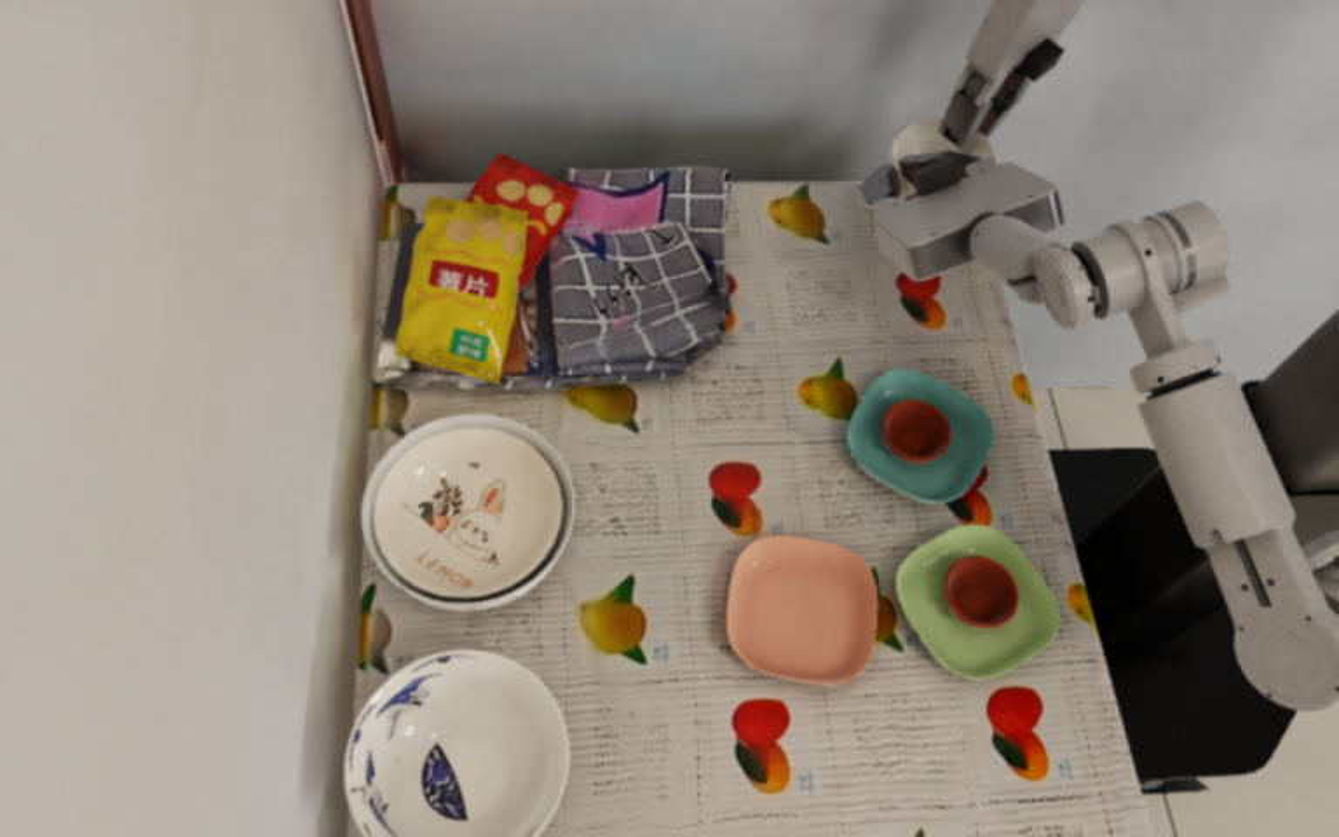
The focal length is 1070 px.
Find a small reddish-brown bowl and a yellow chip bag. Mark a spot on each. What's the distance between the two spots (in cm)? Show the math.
Small reddish-brown bowl: pixel (996, 600), depth ≈ 107.0 cm
Yellow chip bag: pixel (455, 326), depth ≈ 110.4 cm
Difference across the image ≈ 61.4 cm
Depth difference = 110.4 - 107.0 = 3.4 cm
Straight-line distance = √(difference across the image² + depth difference²) = √(61.4² + 3.4²) = 61.5 cm
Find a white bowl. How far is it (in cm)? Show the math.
Location: (450, 534)
Opposite edges: (373, 512), (560, 512)
Apparent size = 560 - 373 = 187 px
Physical size ≈ 18.0 cm
Depth = focal length × physical size / apparent size = 1070 × 18.0 / 187 = 103.0 cm
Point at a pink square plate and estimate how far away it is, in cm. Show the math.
Location: (788, 598)
Opposite edges: (727, 599), (876, 620)
Apparent size = √((876 - 727)² + (620 - 599)²) = 150 px
Physical size ≈ 14.6 cm
Depth = focal length × physical size / apparent size = 1070 × 14.6 / 150 = 104.1 cm
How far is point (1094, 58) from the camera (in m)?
1.37
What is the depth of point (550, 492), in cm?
105.9
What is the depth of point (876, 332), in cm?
123.9
